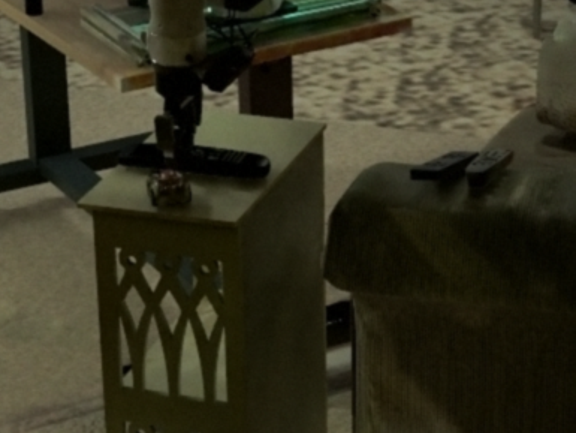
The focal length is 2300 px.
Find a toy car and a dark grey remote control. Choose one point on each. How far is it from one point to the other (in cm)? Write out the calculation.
Toy car: pixel (172, 188), depth: about 346.7 cm
Dark grey remote control: pixel (425, 173), depth: about 362.7 cm
Gap across the image: about 39.9 cm
Depth gap = 362.7 - 346.7 = 16.0 cm
Distance = sqrt(gap across the image^2 + depth gap^2) = sqrt(39.9^2 + 16.0^2) = 43.0 cm
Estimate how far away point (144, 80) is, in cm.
407.2
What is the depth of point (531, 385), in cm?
381.8
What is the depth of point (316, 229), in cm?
378.9
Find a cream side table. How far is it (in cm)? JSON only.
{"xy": [244, 390], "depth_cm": 355.1}
